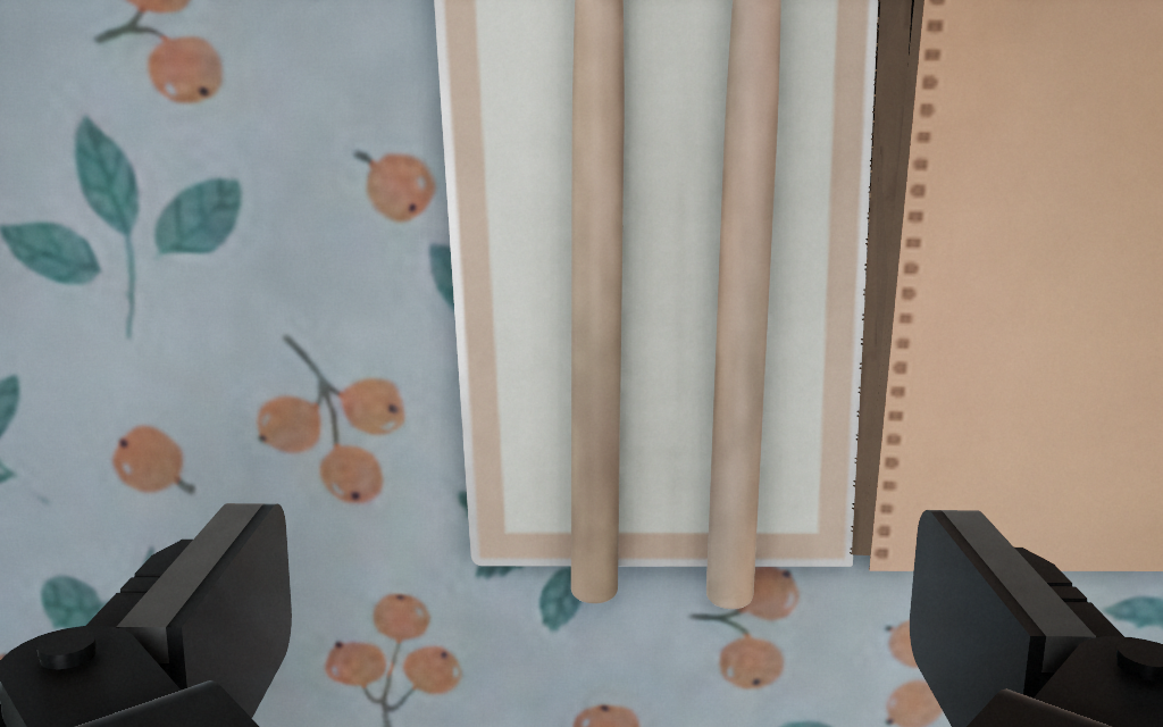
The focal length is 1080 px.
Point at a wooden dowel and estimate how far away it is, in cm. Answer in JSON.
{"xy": [588, 412], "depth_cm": 35.7}
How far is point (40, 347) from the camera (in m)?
0.378
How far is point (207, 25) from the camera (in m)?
0.351
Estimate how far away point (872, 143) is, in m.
0.358
